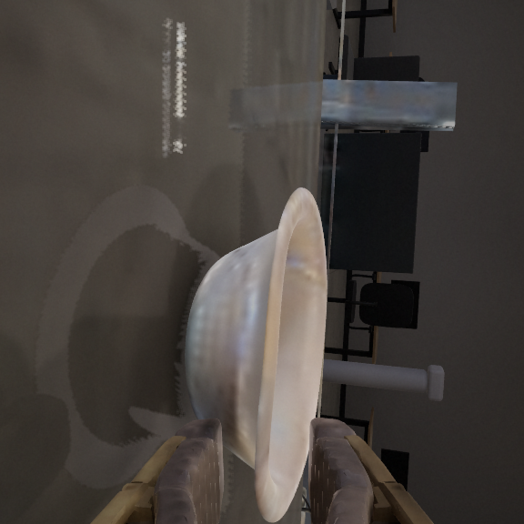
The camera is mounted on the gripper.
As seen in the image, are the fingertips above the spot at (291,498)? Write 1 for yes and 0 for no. 1.
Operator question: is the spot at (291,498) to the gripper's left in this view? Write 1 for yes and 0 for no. 0
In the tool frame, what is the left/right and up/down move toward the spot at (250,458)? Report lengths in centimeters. Left 0.7 cm, then down 2.2 cm.
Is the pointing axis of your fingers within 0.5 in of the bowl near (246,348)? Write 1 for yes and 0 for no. 0
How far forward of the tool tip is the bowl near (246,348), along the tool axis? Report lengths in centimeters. 2.3 cm.
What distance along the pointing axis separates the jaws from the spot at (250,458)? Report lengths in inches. 0.9 in.
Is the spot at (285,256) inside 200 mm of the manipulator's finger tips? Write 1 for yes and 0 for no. 1
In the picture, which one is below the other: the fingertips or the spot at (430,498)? The spot at (430,498).
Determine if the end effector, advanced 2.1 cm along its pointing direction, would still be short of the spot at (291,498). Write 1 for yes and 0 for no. 1
